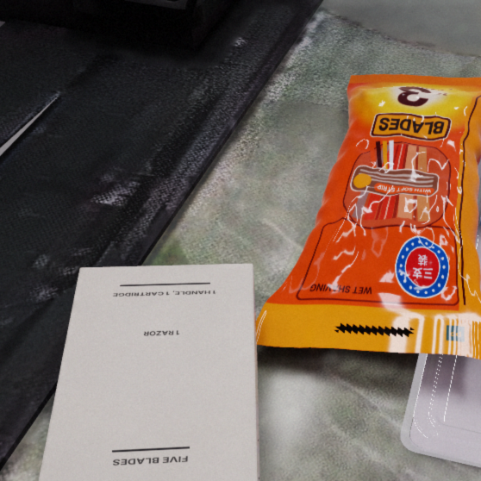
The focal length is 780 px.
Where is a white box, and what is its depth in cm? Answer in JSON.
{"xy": [173, 438], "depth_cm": 20.9}
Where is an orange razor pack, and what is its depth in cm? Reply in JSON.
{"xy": [410, 205], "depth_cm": 29.1}
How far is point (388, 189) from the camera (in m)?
0.300
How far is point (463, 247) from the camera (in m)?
0.279
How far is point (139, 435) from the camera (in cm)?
20.9
